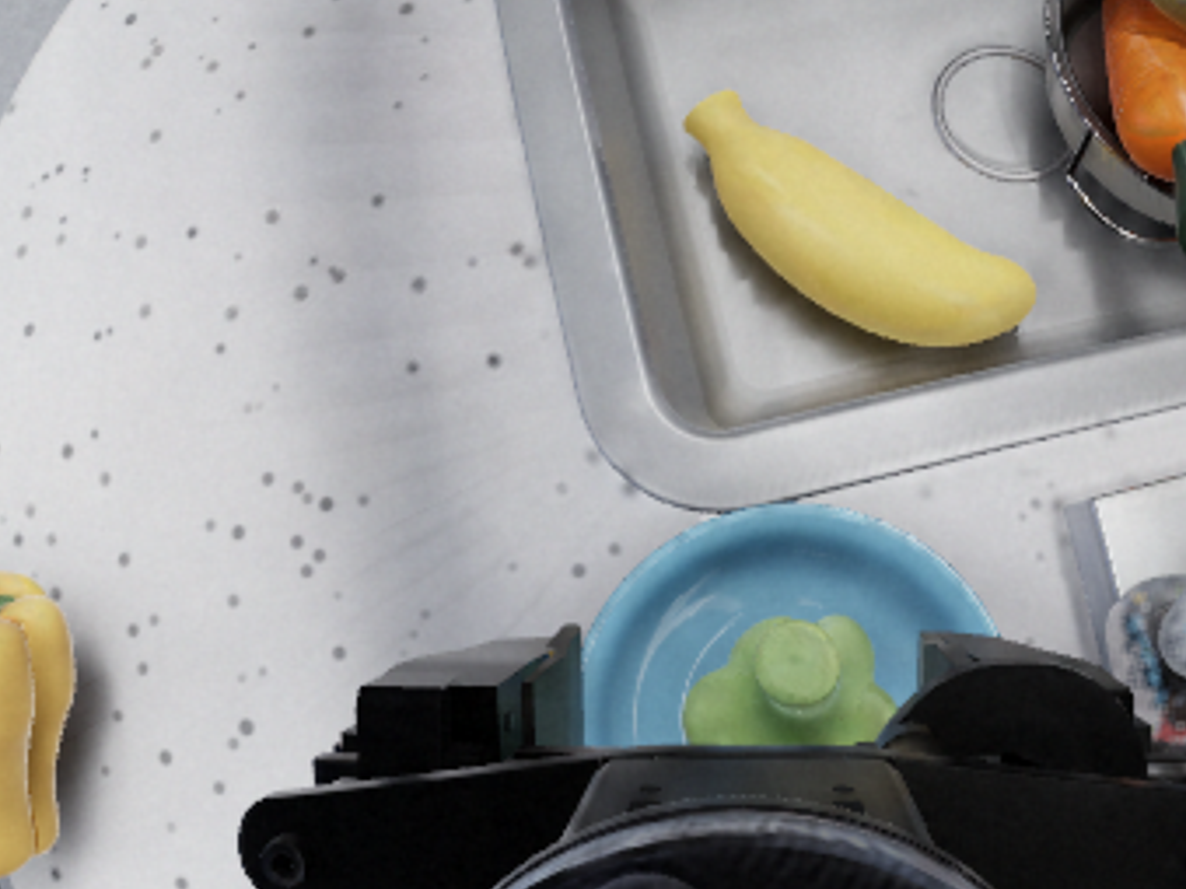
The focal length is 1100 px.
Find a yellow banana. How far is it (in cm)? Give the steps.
Location: (799, 204)
Endpoints: (710, 157), (1000, 334)
Size in pixels = √((1000 − 710)² + (334 − 157)²) = 340 px
Real size ≈ 8.3 cm
Depth = focal length × real size ÷ size in pixels = 1100 × 8.3 ÷ 340 = 26.9 cm
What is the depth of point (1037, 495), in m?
0.21
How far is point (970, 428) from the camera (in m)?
0.21
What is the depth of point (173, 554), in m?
0.21
